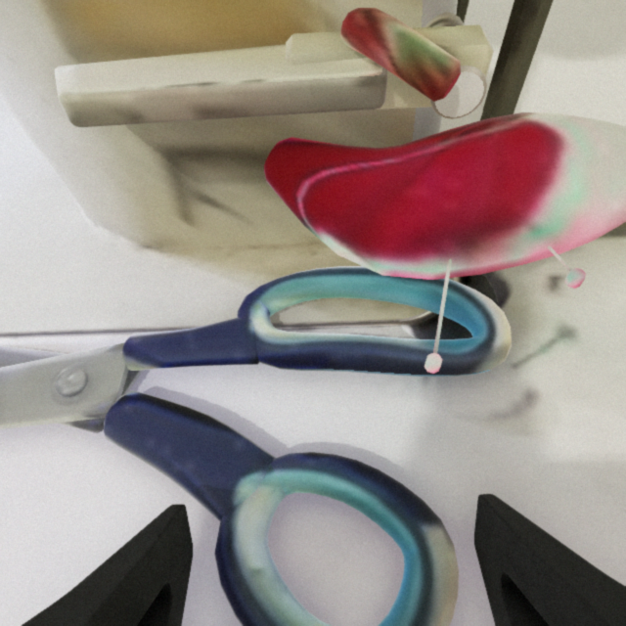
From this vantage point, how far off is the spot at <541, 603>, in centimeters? 7.3 centimeters
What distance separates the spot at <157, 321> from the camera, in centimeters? 15.1 centimeters
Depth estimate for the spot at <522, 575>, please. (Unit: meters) 0.078 meters
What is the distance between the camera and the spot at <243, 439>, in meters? 0.117 meters
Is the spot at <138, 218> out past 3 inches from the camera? yep
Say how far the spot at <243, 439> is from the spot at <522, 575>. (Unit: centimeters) 6.7 centimeters
